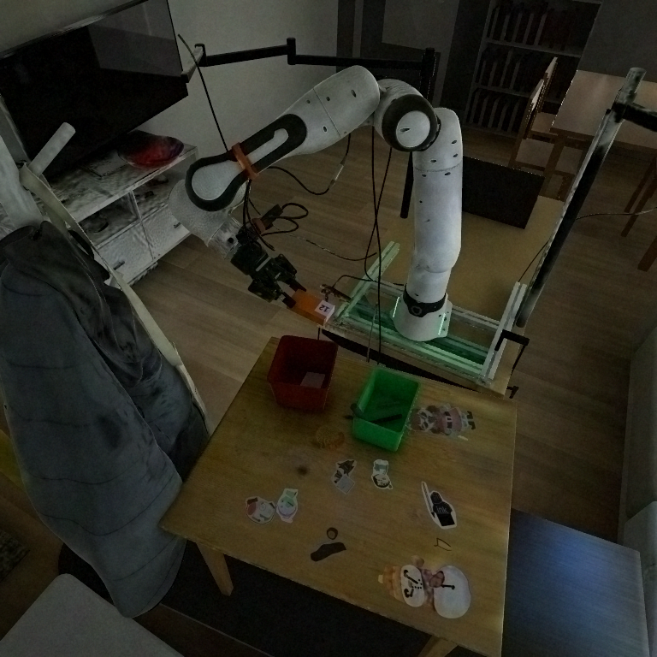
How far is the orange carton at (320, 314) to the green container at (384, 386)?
Around 8.4 in.
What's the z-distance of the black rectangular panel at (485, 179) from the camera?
Somewhere near 70.0 in.
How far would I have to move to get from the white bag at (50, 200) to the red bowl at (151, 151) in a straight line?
It's about 83.4 in.
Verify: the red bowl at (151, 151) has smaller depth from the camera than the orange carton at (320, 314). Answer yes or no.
No
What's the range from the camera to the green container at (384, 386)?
Maybe 39.9 in.
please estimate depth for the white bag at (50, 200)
I'd say 25.9 in.
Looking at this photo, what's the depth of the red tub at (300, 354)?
Roughly 41.2 in from the viewpoint.
